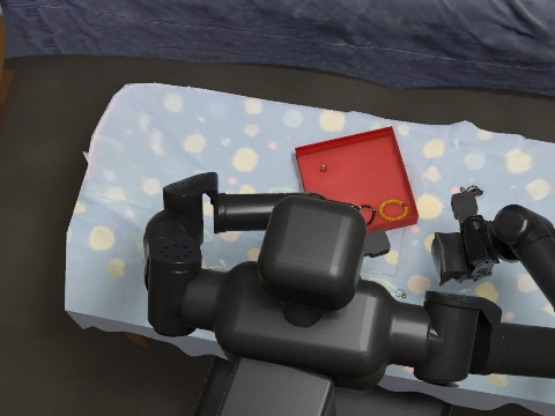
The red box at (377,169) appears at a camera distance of 2.3 m.
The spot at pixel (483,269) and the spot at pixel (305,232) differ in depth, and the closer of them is the spot at pixel (305,232).
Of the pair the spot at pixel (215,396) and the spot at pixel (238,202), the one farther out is the spot at pixel (215,396).
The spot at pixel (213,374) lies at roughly 2.4 m from the camera.
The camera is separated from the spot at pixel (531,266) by 1.8 m.
